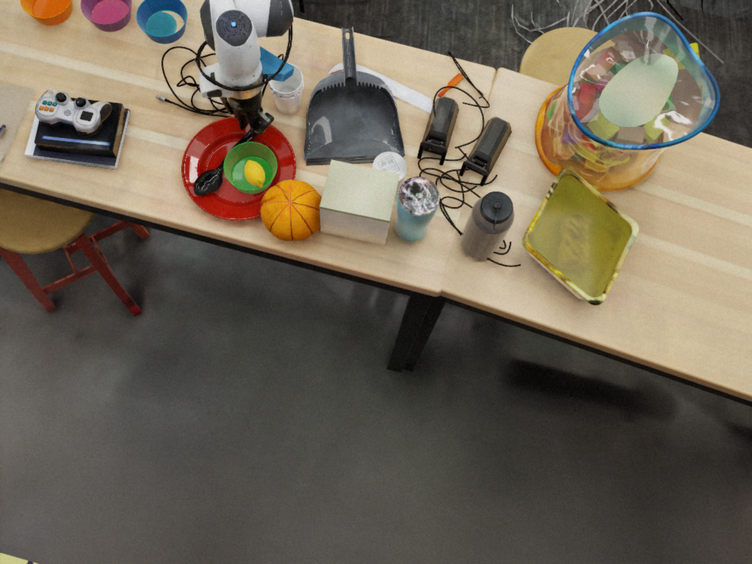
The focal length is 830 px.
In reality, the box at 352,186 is 15 centimeters wide.
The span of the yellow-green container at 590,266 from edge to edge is 22 centimeters.
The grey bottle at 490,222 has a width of 9 centimeters.
